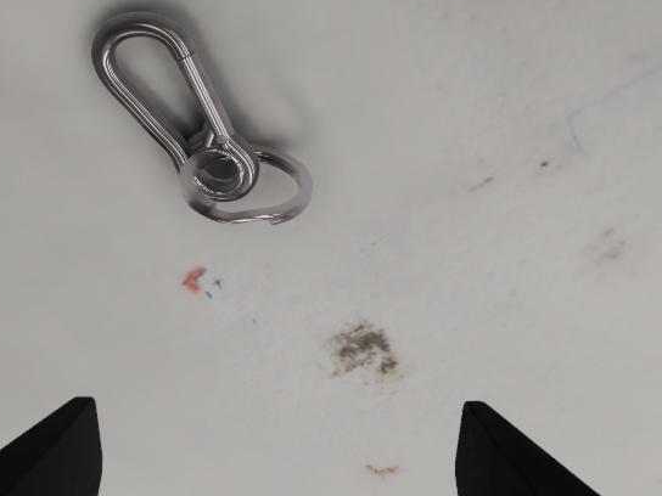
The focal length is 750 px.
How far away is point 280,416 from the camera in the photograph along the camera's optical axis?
0.776 feet

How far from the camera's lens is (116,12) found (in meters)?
0.157

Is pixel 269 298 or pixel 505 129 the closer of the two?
pixel 505 129

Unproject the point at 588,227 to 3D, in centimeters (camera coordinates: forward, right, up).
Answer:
(19.4, 6.6, 0.5)

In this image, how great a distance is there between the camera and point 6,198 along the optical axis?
0.186 m

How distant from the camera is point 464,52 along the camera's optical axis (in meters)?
0.164

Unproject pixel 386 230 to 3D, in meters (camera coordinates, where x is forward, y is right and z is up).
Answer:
(0.193, 0.014, 0.005)

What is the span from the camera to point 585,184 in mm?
186

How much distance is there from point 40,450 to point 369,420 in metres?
0.158

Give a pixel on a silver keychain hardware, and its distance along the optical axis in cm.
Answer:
(192,163), 16.6 cm

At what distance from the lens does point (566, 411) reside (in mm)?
237

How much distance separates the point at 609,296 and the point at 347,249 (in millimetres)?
73

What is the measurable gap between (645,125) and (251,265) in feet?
0.337

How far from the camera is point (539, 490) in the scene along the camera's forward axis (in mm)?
83

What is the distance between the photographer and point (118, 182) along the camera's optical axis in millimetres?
183
